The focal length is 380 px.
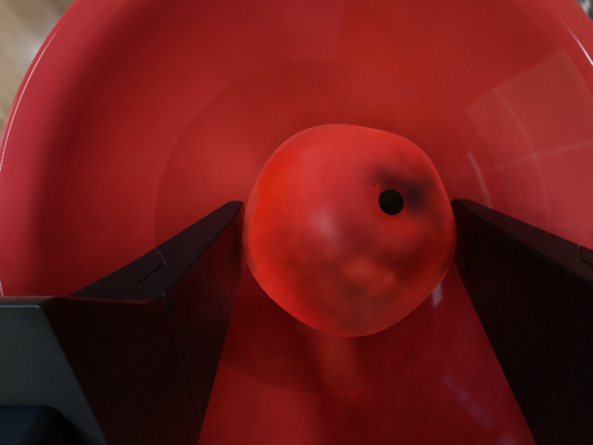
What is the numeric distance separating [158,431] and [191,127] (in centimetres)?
9.0

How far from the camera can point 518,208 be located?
125 mm

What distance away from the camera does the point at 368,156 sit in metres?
0.09

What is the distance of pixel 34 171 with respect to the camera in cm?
8.8

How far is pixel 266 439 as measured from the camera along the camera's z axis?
0.377ft

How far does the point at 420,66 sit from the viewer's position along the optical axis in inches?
4.85

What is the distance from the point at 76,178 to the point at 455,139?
0.12 meters

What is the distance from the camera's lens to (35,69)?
0.279 feet

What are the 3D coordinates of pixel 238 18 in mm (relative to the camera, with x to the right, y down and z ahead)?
(-16, -58, 109)

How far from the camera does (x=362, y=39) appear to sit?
12.1 centimetres

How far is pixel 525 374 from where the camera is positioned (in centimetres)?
7.8

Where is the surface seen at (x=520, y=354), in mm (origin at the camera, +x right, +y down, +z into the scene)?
(46, 27, 79)

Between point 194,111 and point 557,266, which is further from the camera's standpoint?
point 194,111

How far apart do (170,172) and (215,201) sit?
1.8cm

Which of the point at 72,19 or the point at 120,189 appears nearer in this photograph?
the point at 72,19

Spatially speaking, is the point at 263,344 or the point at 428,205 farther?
the point at 263,344

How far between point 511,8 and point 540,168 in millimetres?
47

